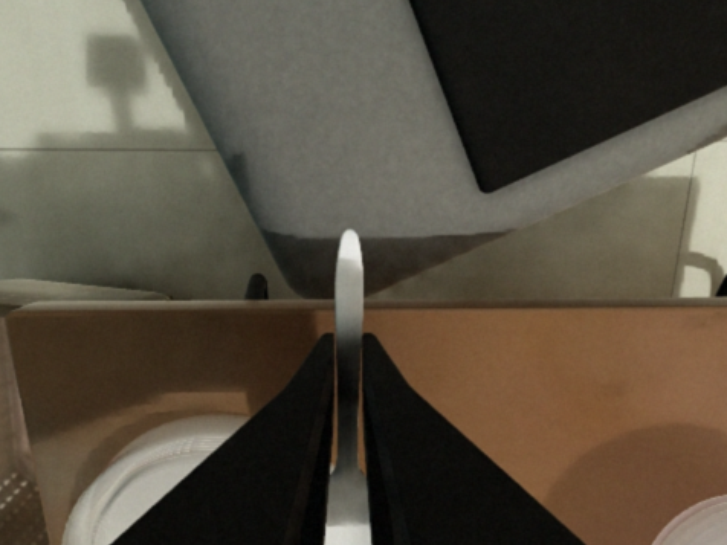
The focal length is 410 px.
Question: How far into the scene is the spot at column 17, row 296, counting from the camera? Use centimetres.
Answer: 28.3 cm

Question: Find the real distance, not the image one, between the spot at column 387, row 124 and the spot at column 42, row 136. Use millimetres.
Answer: 377 mm

